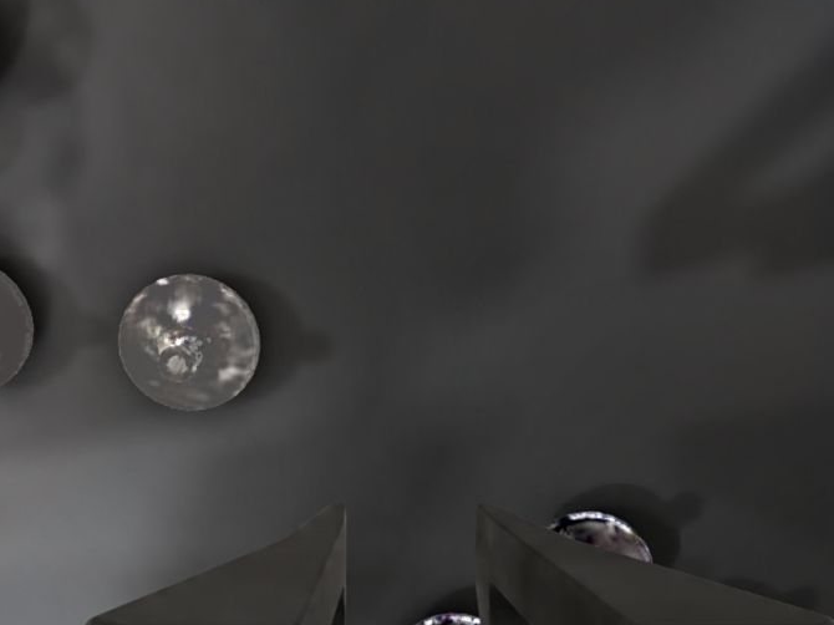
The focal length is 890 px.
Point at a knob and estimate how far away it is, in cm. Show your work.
Location: (209, 354)
Edge pixels: (139, 292), (238, 392)
Span in pixels = sqrt((238 - 139)^2 + (392 - 292)^2) = 141 px
Actual span ≈ 3.0 cm
Distance = focal length * actual span / span in pixels = 890 * 3.0 / 141 = 18.9 cm
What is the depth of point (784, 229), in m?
0.192
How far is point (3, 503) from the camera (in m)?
0.205
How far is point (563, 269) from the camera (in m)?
0.194
